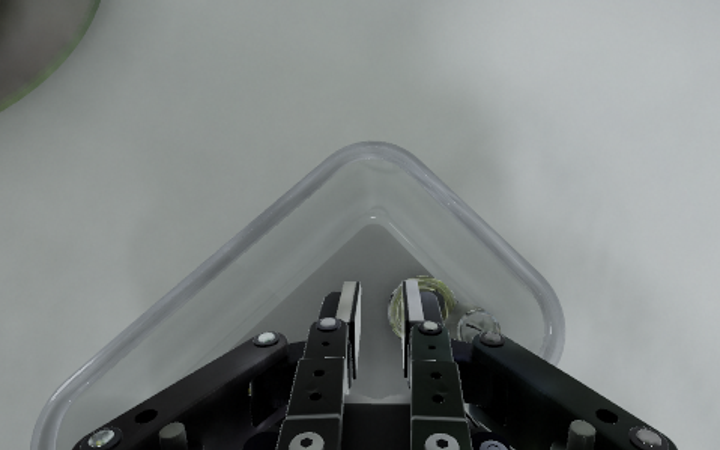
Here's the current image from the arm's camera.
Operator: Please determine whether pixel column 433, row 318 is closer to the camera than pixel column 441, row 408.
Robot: no
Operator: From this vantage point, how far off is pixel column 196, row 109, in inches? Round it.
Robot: 10 inches
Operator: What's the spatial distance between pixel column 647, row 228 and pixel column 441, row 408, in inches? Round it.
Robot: 7 inches
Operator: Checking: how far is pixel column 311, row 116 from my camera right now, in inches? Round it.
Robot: 10 inches
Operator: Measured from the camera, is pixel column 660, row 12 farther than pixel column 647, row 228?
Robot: yes
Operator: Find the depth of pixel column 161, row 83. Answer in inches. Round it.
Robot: 10 inches
